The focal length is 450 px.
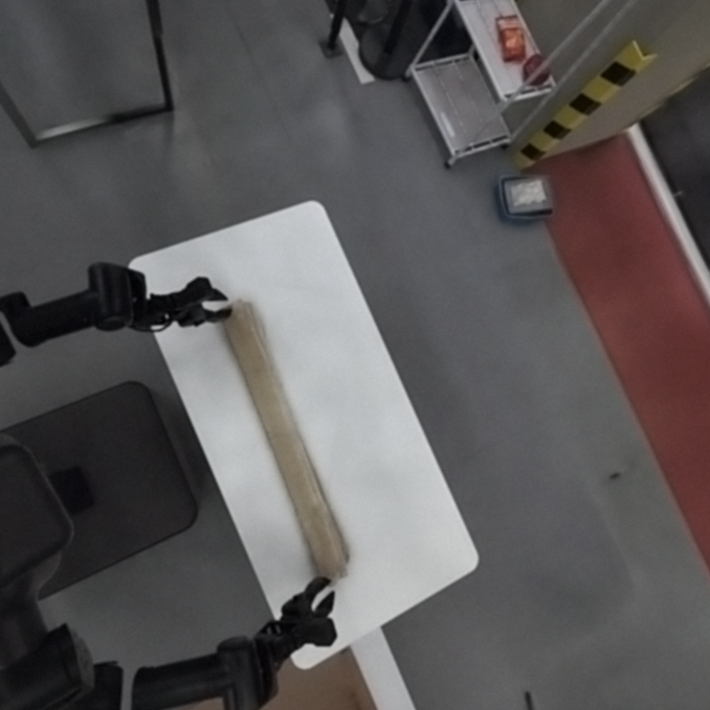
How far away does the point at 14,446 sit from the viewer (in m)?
0.535

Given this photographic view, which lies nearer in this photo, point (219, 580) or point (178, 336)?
point (178, 336)

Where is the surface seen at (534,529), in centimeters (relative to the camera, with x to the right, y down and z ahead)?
(88.8, 86.5, 227.2)

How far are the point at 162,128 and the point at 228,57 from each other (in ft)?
1.699

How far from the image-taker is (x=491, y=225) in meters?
2.495

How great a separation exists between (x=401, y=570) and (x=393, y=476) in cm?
26.0

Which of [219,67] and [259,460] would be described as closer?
[259,460]

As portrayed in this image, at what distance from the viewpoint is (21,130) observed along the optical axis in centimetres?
182.9

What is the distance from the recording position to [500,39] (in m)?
2.110

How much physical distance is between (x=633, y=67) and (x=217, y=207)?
1.828 metres

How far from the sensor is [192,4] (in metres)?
2.252

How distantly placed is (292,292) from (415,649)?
171.9 centimetres

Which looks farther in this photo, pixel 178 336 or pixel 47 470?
pixel 47 470

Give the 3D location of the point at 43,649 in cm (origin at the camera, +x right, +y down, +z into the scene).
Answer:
(-41.7, 39.5, 58.5)

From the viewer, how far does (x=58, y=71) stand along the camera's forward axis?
202.9 cm

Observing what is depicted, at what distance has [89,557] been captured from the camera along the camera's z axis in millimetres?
1490

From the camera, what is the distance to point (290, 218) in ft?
4.464
